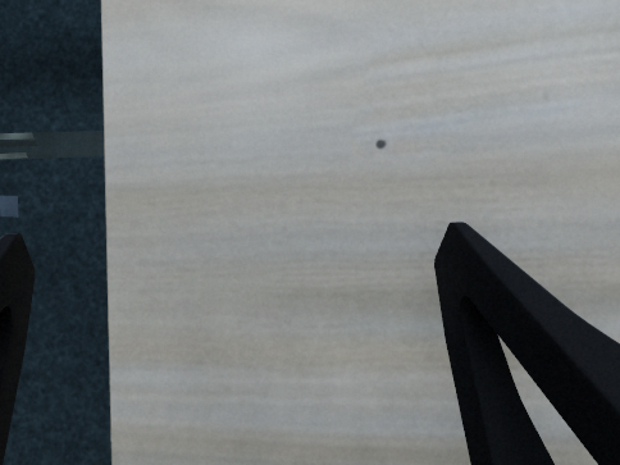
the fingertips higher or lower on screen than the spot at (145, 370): Higher.
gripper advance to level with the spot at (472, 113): 6 centimeters.
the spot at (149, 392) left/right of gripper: Left.
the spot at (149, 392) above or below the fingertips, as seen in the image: Below.
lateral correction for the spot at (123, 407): Left: 4 centimeters.
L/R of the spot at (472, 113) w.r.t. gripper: Right.
